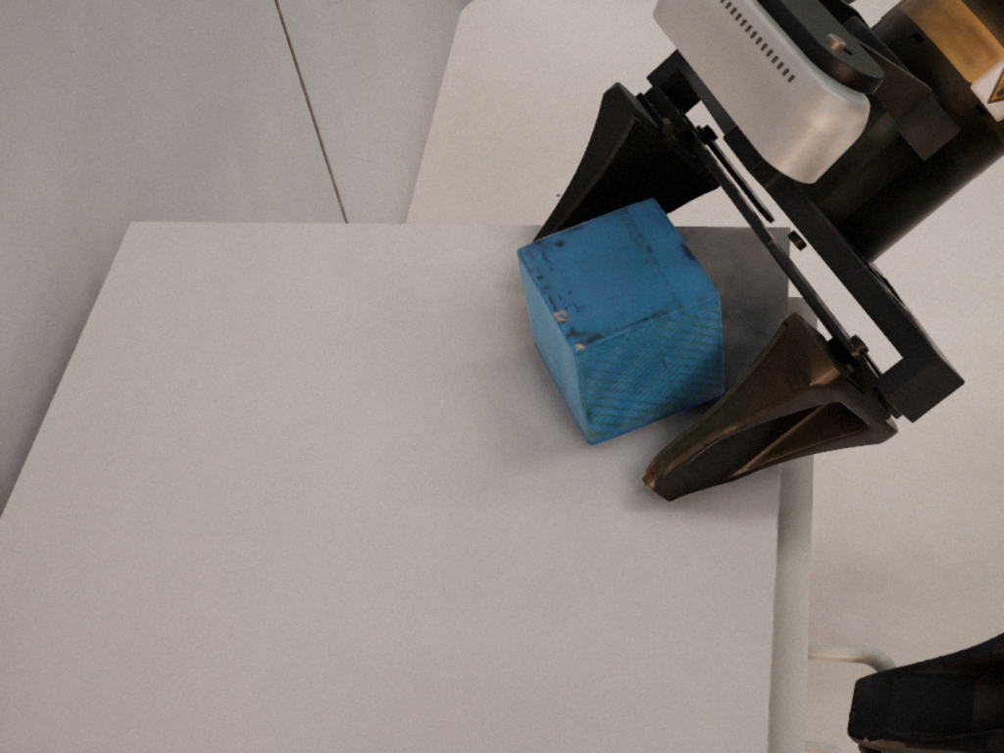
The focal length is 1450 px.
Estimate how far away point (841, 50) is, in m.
0.376
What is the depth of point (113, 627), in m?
0.460
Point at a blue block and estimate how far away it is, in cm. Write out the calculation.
Pixel: (610, 365)
Endpoints: (588, 220), (665, 417)
Apparent size = √((665 - 588)² + (417 - 220)²) = 212 px
Real size ≈ 7.0 cm
Depth = focal length · real size / apparent size = 1450 · 7.0 / 212 = 47.9 cm
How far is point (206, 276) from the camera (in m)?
0.556
